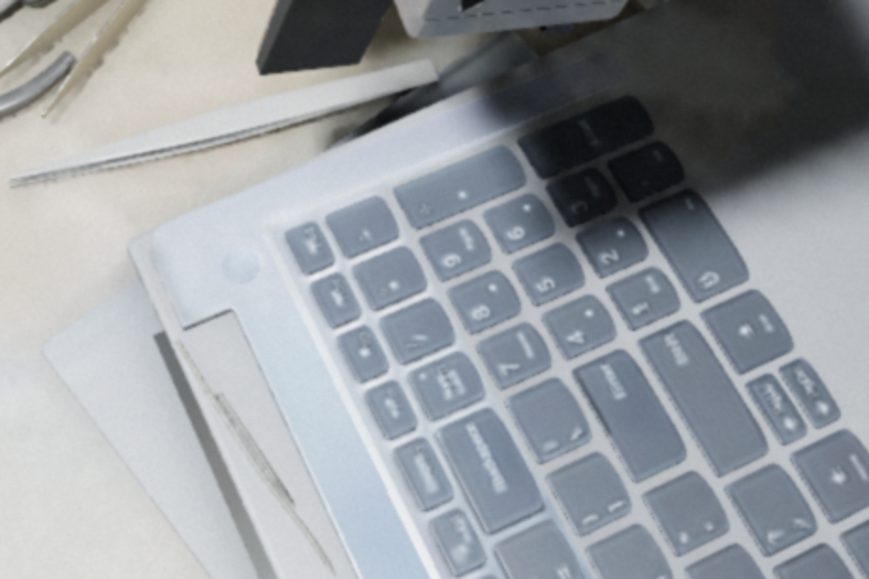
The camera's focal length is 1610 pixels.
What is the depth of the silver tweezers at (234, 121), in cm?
43.7
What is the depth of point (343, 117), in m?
0.45
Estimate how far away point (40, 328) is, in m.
0.41
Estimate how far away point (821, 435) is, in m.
0.39
